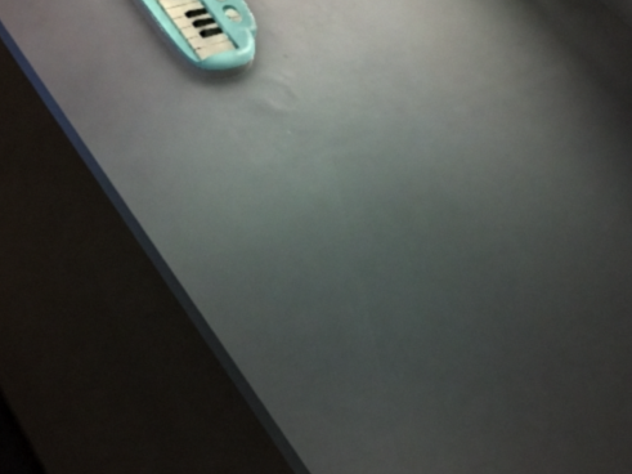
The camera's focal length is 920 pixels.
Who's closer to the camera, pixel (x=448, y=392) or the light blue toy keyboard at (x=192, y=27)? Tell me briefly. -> Pixel (x=448, y=392), it seems.
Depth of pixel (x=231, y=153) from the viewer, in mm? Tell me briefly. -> Estimated at 785 millimeters.
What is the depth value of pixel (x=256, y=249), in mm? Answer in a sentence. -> It's roughly 728 millimeters from the lens.
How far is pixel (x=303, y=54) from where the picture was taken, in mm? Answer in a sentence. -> Its depth is about 878 millimeters.
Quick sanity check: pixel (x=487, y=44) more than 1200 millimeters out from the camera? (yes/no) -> No
